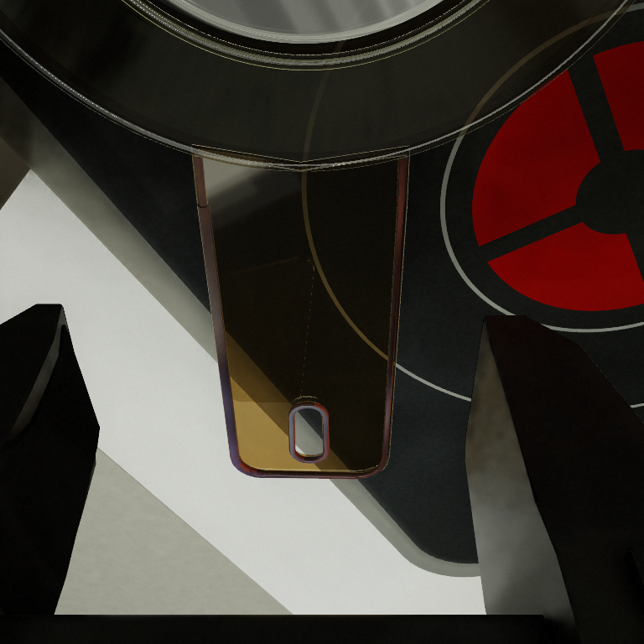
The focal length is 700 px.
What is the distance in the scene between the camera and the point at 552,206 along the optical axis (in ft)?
0.390

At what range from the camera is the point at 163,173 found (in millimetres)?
117

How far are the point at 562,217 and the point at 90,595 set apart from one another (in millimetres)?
1685

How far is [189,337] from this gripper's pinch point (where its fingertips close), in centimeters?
5.4

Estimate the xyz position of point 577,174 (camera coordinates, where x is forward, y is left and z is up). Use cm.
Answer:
(11.5, -4.2, 2.4)

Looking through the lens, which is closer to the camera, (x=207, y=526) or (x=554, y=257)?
(x=554, y=257)

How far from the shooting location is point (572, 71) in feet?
0.342

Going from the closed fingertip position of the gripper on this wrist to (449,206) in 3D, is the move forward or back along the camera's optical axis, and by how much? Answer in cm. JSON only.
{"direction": "forward", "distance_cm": 2.2}

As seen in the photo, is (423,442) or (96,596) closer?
(423,442)

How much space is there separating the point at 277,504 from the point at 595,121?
12.2 centimetres

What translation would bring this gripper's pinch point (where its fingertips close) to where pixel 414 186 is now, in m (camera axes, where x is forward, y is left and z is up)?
(0.020, -0.021, 0.029)

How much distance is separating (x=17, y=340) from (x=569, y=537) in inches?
2.57

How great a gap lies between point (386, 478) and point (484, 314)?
54 millimetres

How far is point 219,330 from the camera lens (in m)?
0.108

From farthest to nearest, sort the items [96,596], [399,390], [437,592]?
[96,596] > [437,592] > [399,390]

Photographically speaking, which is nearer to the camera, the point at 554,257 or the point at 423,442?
the point at 554,257

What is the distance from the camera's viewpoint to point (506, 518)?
0.254 ft

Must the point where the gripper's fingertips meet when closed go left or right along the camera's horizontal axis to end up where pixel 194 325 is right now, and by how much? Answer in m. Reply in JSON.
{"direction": "left", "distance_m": 0.020}

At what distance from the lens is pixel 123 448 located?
171 millimetres

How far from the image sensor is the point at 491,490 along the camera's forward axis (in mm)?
85

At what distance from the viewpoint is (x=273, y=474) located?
0.431 feet

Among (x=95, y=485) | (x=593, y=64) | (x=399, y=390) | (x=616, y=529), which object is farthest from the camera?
(x=95, y=485)

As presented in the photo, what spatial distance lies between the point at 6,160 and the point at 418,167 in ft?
0.222

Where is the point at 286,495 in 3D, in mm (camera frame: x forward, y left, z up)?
(181, 9, -45)

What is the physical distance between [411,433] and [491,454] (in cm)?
7.3

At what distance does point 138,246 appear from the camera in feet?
0.415

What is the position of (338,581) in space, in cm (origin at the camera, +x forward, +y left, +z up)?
(20.8, -0.5, -7.7)
